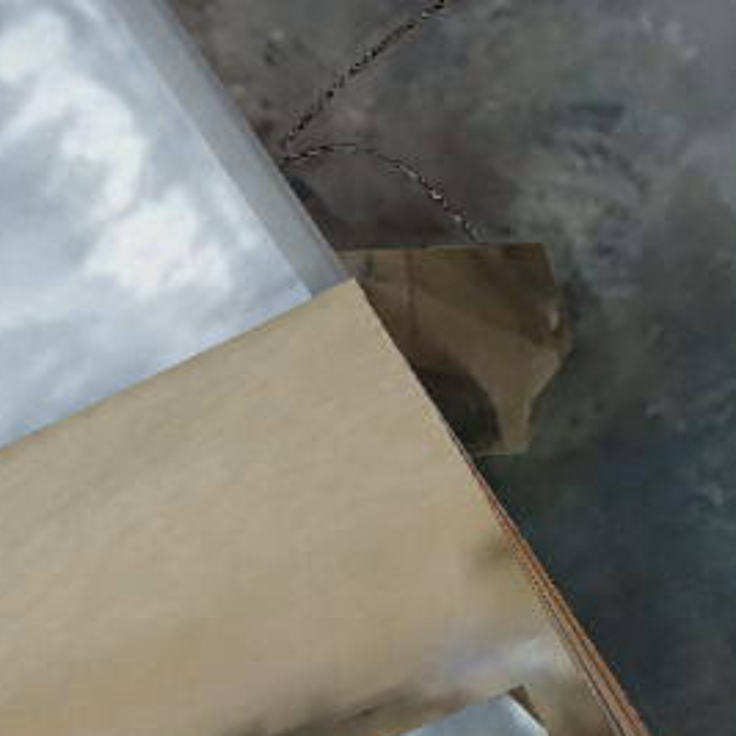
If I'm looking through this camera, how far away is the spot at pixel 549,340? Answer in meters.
1.049
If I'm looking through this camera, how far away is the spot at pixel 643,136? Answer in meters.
0.964
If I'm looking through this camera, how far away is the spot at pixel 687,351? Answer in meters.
1.089
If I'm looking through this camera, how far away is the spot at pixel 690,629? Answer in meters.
1.274
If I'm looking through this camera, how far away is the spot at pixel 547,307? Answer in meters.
1.029
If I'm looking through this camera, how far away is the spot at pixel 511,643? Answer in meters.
0.081
